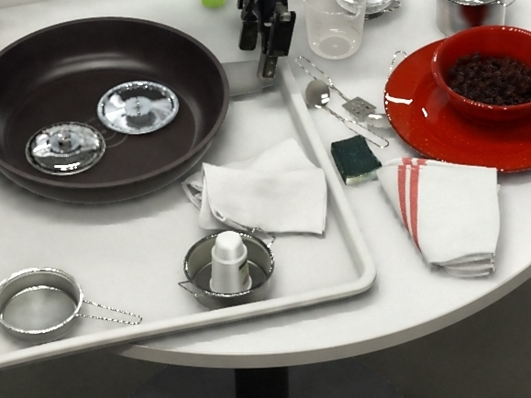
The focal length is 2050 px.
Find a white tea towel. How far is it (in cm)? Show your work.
Location: (275, 182)
Opposite edges: (182, 181), (326, 186)
Size in the image = sqrt((326 - 182)^2 + (186 - 181)^2) = 144 px
Real size: about 16.9 cm
Depth = focal length * real size / size in the image = 2050 * 16.9 / 144 = 240.6 cm
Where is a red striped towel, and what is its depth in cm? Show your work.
Location: (460, 218)
Opposite edges: (399, 216), (499, 218)
Size in the image = sqrt((499 - 399)^2 + (218 - 216)^2) = 100 px
Real size: about 11.7 cm
Depth = focal length * real size / size in the image = 2050 * 11.7 / 100 = 239.8 cm
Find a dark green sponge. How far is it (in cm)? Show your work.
Location: (345, 153)
Opposite edges: (337, 167), (372, 151)
Size in the image = sqrt((372 - 337)^2 + (167 - 151)^2) = 38 px
Real size: about 4.6 cm
Depth = focal length * real size / size in the image = 2050 * 4.6 / 38 = 248.2 cm
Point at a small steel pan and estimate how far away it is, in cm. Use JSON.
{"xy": [52, 294], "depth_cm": 226.1}
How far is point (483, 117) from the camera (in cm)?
246.3
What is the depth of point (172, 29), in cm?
253.7
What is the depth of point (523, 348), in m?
3.198
